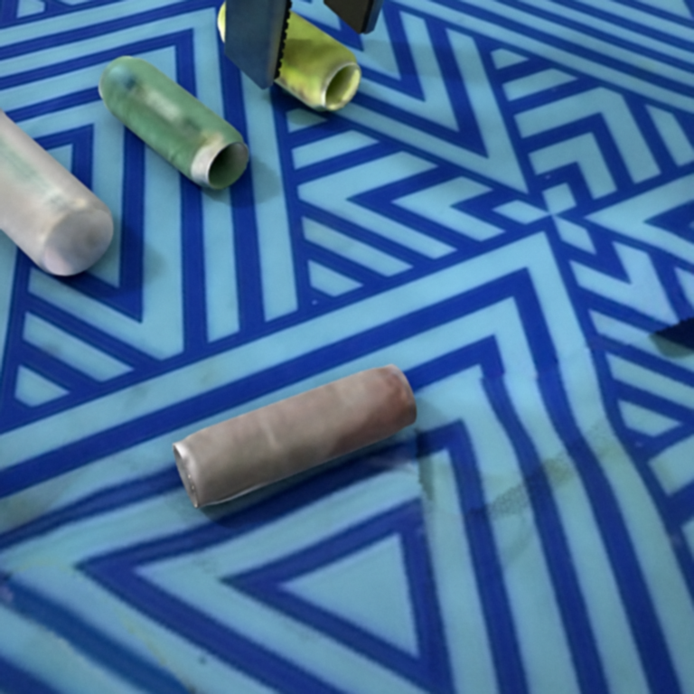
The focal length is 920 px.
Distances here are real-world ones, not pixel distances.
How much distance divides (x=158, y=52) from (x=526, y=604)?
240mm

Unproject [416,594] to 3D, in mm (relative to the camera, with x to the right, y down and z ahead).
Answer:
(17, 60, 222)

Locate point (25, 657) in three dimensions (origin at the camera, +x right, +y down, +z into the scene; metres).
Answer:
(-0.072, 0.069, 0.206)

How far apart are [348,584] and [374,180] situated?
14.4 centimetres

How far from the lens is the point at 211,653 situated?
21.0 cm

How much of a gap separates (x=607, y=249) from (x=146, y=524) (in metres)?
0.17

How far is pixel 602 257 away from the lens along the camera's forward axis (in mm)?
296

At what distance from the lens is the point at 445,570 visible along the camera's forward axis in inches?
8.90

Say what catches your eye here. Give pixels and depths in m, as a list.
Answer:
- pinkish-beige thread spool (218, 456): 0.220 m
- off-white thread spool (74, 235): 0.261 m
- green thread spool (135, 107): 0.297 m

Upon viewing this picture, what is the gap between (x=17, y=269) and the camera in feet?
0.90

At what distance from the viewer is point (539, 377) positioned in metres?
0.26

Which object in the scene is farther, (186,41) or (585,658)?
(186,41)

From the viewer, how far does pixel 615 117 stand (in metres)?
0.34

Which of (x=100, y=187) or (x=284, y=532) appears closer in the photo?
(x=284, y=532)

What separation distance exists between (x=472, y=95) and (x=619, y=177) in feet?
0.21

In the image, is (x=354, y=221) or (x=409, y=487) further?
(x=354, y=221)

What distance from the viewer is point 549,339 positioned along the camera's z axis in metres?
0.27

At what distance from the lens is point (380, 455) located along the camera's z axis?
0.803ft
